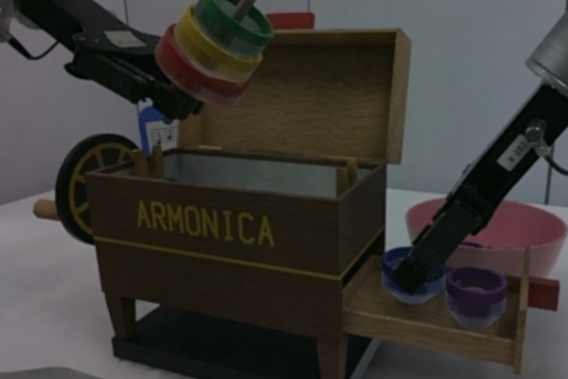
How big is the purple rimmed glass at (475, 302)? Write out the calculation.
Physical size ≈ 4.2 cm
Opposite edges: (475, 267), (475, 328)
Size in the image = 328 - 267 = 61 px
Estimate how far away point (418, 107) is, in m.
0.832
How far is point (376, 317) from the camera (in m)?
0.313
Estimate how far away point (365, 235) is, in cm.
35.0
